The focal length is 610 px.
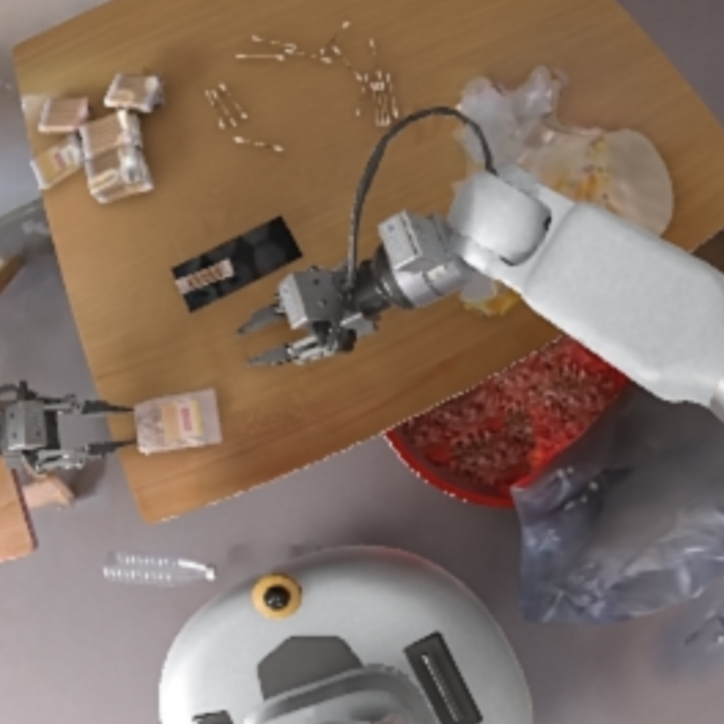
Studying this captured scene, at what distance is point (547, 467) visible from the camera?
0.938 metres

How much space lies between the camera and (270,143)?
0.729 metres

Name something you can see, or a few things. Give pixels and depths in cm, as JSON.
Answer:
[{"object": "translucent plastic bag", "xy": [607, 555], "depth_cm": 83.9}, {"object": "clear bag", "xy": [157, 426], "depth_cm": 65.3}, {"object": "black rectangular sheet", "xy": [275, 242], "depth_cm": 70.4}]

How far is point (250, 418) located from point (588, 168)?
506 mm

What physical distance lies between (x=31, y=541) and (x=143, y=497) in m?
0.158

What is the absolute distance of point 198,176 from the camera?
0.722m

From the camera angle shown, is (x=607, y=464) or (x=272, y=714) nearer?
(x=272, y=714)

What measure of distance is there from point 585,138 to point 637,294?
0.402 m

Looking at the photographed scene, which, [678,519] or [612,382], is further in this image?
[612,382]

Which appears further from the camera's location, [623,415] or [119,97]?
[623,415]

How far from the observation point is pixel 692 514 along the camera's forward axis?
0.952 metres

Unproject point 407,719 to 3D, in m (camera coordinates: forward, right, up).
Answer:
(0.777, 0.081, -0.513)

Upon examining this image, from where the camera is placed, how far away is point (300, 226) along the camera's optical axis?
71.0cm

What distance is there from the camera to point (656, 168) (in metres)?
0.715

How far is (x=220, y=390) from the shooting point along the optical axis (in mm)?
677

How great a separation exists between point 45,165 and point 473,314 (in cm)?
58.4

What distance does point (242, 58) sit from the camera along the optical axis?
2.470 ft

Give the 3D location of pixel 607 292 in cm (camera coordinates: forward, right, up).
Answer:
(42.6, 18.0, 4.1)
